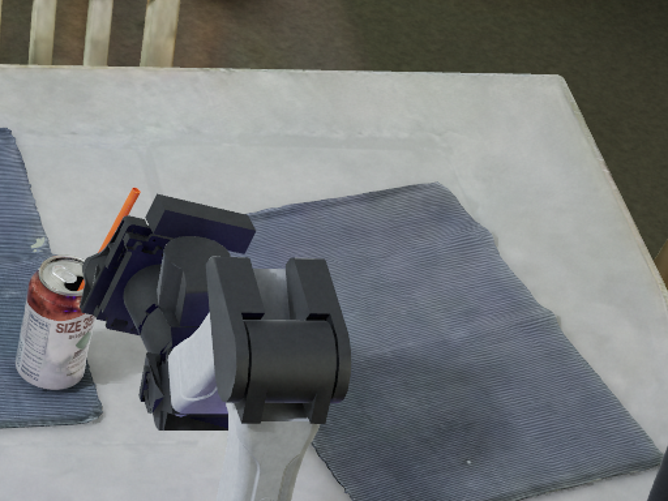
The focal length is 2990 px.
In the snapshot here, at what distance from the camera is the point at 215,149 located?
312.3cm

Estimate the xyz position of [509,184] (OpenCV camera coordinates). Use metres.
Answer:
(0.187, -0.070, 3.182)

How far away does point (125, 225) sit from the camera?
8.504 ft

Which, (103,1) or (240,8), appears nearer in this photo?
(103,1)

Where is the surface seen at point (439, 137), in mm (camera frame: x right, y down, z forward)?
(113, -121, 3221)

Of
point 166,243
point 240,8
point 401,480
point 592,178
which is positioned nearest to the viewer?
point 166,243

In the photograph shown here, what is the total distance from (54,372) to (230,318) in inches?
21.99

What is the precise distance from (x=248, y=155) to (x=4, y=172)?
0.876 ft

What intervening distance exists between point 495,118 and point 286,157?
0.266m

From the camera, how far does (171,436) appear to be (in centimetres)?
277.3

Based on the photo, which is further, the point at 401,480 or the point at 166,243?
the point at 401,480

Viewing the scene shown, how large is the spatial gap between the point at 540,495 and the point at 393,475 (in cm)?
14.3

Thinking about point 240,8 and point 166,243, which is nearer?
point 166,243

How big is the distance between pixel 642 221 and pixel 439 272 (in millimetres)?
1464

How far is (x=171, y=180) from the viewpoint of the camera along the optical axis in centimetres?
306.7

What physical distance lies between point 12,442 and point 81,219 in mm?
338

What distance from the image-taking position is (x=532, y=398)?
2916 millimetres

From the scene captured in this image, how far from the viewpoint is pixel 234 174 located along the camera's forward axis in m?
3.097

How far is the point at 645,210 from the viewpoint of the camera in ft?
14.694

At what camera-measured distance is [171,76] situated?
3206mm

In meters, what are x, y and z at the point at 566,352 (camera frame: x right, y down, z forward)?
(0.232, 0.102, 2.981)

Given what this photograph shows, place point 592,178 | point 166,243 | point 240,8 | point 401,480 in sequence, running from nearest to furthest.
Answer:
point 166,243
point 401,480
point 592,178
point 240,8

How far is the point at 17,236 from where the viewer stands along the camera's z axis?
2.945 m
